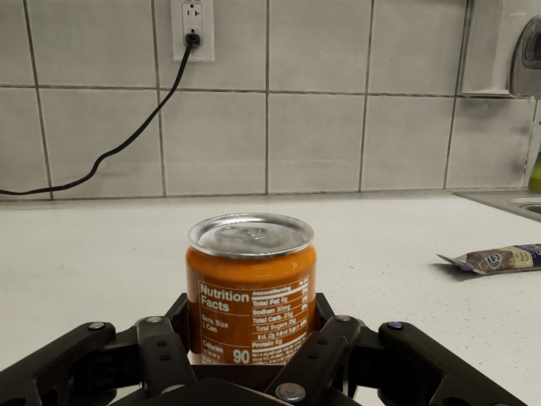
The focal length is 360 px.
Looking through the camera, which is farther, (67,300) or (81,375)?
(67,300)

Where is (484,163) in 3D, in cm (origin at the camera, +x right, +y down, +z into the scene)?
(48.3, -9.0, 80.1)

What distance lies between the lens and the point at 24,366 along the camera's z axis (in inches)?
3.96

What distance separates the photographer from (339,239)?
1.536ft

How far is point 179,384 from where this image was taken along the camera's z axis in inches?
3.35

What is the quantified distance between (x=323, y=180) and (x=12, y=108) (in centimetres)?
58.2

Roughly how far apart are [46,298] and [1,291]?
0.168ft

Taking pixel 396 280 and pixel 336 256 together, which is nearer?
pixel 396 280

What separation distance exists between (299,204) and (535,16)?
1.773 feet

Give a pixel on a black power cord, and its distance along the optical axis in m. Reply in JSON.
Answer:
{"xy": [176, 82], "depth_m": 0.588}

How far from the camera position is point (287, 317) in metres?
0.137

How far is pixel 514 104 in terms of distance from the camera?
2.560 ft

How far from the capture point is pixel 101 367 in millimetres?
122

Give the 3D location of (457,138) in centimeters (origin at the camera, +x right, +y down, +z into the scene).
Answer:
(40.8, -14.0, 77.5)

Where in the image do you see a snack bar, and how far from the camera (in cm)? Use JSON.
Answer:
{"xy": [532, 260], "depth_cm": 37.2}

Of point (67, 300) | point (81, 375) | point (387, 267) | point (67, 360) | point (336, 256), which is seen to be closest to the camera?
point (67, 360)

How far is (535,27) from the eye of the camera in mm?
636

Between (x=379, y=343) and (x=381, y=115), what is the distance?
2.217ft

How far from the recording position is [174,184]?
0.693 meters
